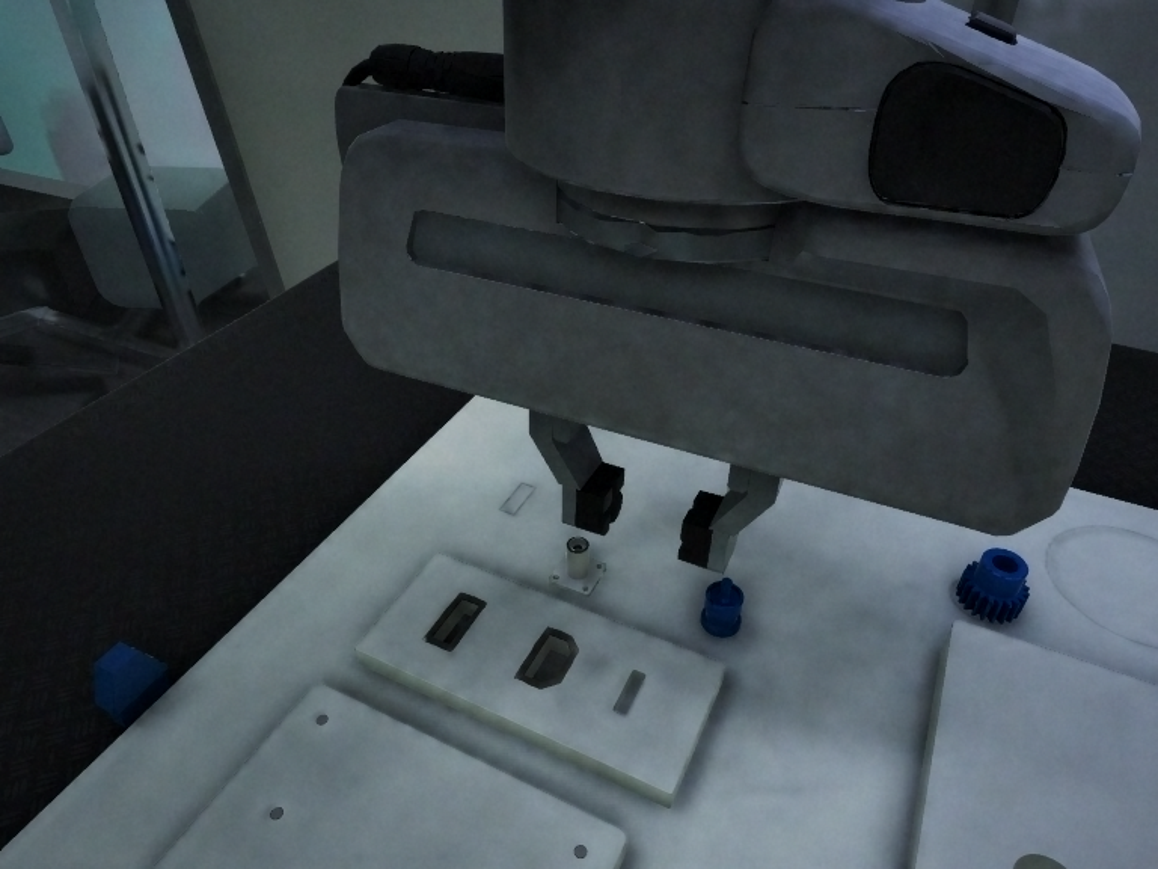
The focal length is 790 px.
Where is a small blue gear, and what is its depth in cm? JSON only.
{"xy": [1006, 587], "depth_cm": 27.8}
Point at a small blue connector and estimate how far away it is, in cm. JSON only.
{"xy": [722, 607], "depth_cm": 27.3}
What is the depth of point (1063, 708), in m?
0.243
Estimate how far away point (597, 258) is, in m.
0.197
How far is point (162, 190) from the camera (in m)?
1.857
